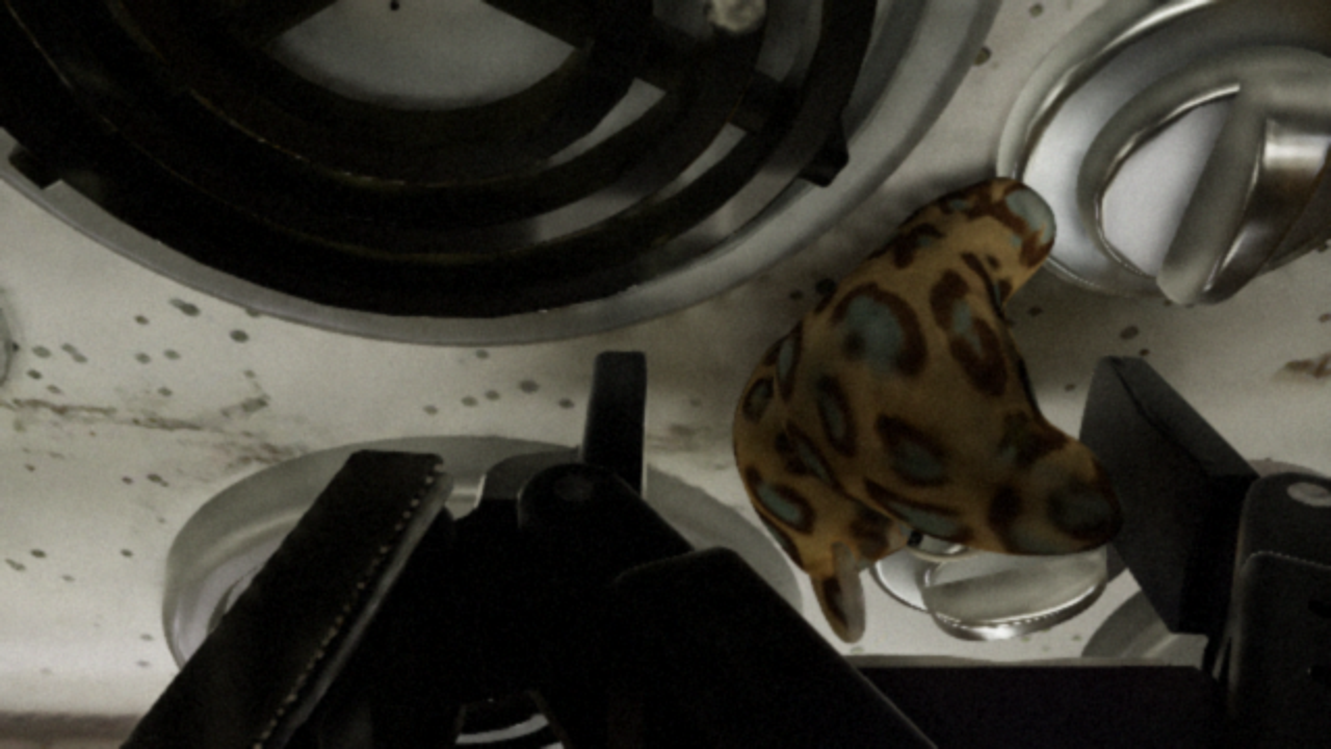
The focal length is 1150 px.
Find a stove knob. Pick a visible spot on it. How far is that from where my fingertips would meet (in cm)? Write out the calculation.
Where the fingertips would meet: pixel (859, 392), depth ≈ 17.2 cm
Stove knob: pixel (1213, 194), depth ≈ 14.2 cm
Forward = object depth - fingertip depth = 14.2 - 17.2 = -3.0 cm
Right of the fingertips ≈ 3.9 cm
Down from the fingertips ≈ -2.5 cm
Total distance = sqrt(forward^2 + right^2 + down^2) = sqrt((-3.0)^2 + 3.9^2 + (-2.5)^2) = 5.5 cm
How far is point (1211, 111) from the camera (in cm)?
13.6
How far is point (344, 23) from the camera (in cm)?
13.3
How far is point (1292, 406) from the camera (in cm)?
19.6
